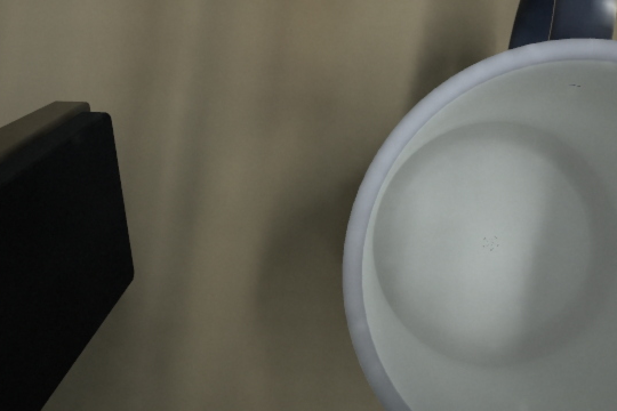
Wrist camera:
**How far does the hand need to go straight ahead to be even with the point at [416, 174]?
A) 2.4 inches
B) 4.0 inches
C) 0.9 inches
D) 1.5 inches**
B

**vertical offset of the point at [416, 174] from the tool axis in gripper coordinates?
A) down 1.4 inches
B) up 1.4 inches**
A

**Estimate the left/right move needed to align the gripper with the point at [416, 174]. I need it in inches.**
Right 0.4 inches

